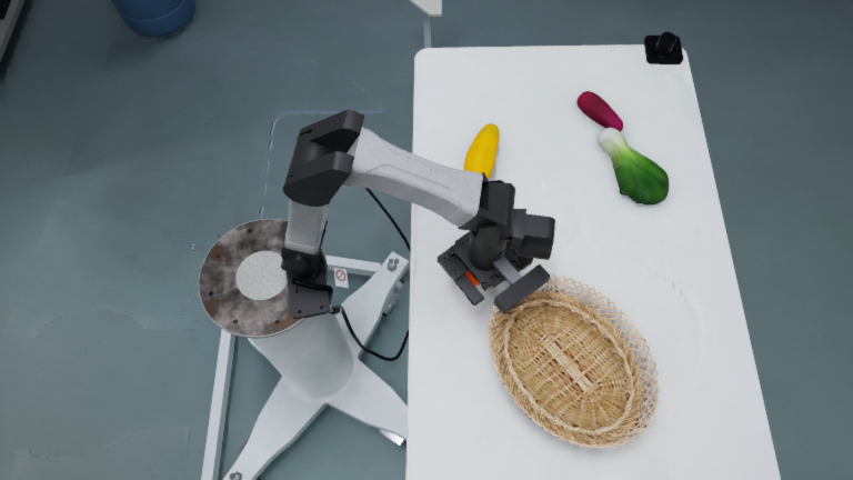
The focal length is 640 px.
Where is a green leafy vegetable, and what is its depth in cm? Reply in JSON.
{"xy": [631, 165], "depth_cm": 121.9}
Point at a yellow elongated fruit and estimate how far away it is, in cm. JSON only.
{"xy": [482, 150], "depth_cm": 122.2}
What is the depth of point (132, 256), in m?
2.053
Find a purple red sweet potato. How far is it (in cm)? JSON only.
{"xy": [608, 119], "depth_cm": 128.3}
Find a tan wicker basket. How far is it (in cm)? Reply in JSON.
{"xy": [593, 372], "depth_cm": 108.3}
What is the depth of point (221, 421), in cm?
174.3
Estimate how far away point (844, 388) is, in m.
1.813
